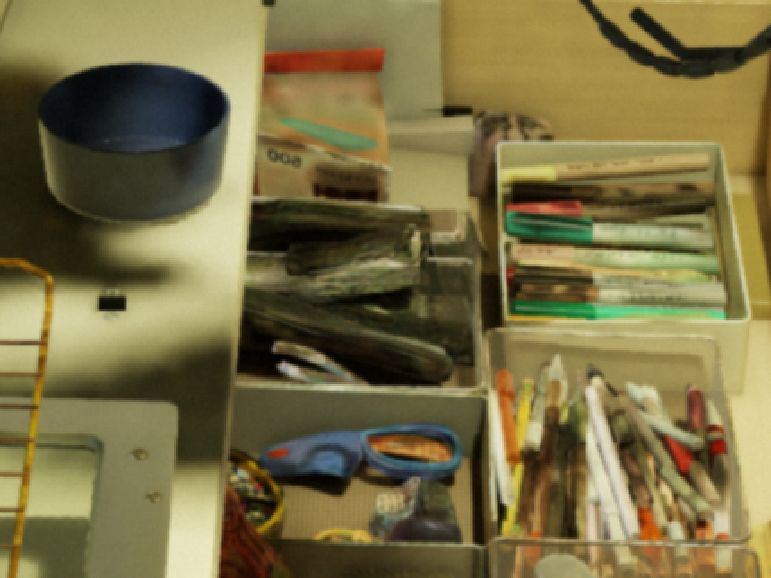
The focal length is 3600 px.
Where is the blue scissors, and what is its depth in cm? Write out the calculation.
Location: (336, 458)
Endpoints: (263, 451), (462, 451)
Size in pixels = 462 - 263 = 199 px
True size ≈ 11.8 cm
Distance from the camera = focal length * true size / size in pixels = 3600 * 11.8 / 199 = 213.5 cm
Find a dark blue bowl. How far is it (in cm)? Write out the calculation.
Location: (174, 130)
Endpoints: (41, 142), (227, 142)
Size in pixels = 227 - 41 = 186 px
True size ≈ 10.3 cm
Distance from the camera = focal length * true size / size in pixels = 3600 * 10.3 / 186 = 199.4 cm
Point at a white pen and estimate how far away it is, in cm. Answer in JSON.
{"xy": [617, 476], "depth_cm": 208.8}
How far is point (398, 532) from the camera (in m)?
2.021
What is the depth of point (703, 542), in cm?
200.8
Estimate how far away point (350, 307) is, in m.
2.248
